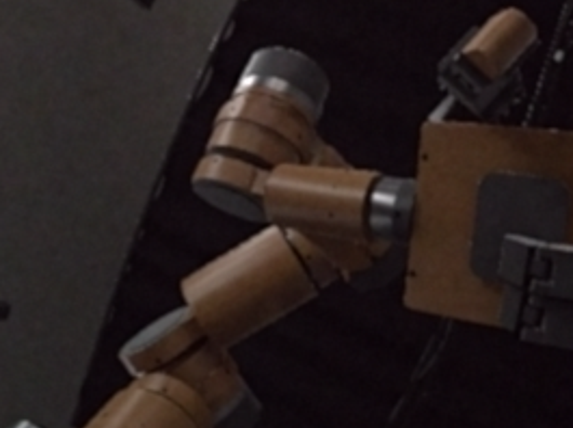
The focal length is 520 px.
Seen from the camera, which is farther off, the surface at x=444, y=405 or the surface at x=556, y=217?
the surface at x=444, y=405
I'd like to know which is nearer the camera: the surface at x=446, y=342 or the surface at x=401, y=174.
the surface at x=446, y=342
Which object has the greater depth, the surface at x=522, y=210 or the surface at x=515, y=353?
the surface at x=515, y=353
